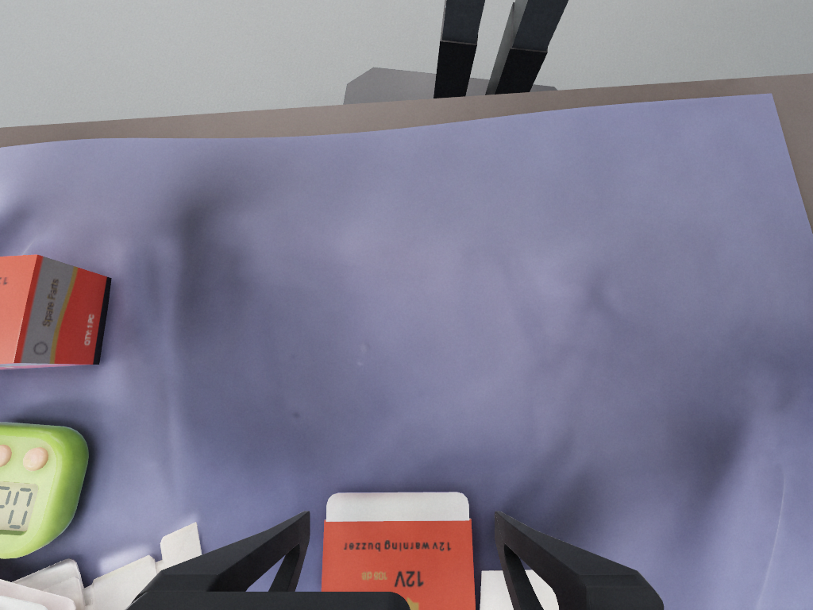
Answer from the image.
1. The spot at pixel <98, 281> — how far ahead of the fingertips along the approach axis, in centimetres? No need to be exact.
3 centimetres
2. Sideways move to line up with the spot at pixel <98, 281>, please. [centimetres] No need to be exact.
Left: 18 centimetres
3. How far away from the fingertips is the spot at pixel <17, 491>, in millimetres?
196 millimetres
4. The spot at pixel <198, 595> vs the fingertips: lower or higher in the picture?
Lower
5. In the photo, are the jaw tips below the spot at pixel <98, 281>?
Yes
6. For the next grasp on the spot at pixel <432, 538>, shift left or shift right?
Right
